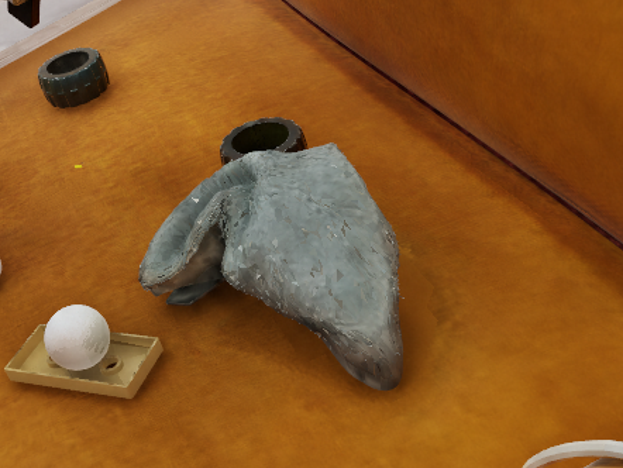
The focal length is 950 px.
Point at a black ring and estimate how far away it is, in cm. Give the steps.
Position in the image: (62, 78)
Opposite edges: (42, 90), (105, 65)
Apparent size = √((105 - 42)² + (90 - 65)²) = 68 px
Actual size ≈ 6.0 cm
Depth = focal length · actual size / apparent size = 950 · 6.0 / 68 = 83.8 cm
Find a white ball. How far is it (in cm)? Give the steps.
Position in the image: (72, 347)
Opposite edges: (53, 360), (99, 314)
Apparent size = √((99 - 53)² + (360 - 314)²) = 65 px
Actual size ≈ 3.6 cm
Depth = focal length · actual size / apparent size = 950 · 3.6 / 65 = 52.6 cm
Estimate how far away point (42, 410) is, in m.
0.54
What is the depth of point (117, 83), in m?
0.85
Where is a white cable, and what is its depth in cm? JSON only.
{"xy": [572, 450], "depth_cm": 30.4}
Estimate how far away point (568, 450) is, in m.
0.31
